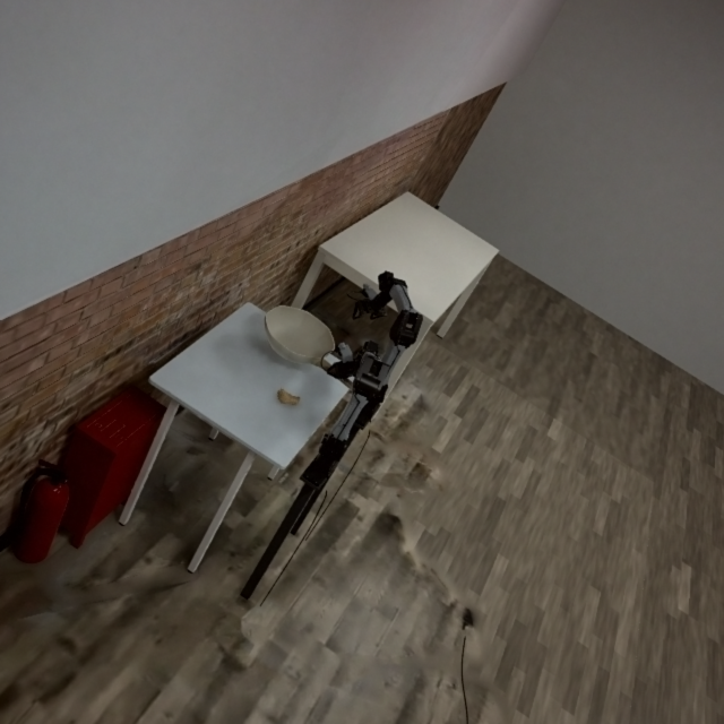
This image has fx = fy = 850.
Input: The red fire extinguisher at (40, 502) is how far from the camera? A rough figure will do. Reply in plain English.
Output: From the lens, the red fire extinguisher at (40, 502) is about 10 feet away.
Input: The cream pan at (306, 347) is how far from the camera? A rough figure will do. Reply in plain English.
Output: From the lens, the cream pan at (306, 347) is about 12 feet away.
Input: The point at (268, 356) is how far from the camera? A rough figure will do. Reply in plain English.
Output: From the lens, the point at (268, 356) is about 11 feet away.
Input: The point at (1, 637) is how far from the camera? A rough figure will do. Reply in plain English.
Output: From the lens, the point at (1, 637) is about 9 feet away.
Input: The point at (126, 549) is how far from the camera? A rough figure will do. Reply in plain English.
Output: From the lens, the point at (126, 549) is about 11 feet away.
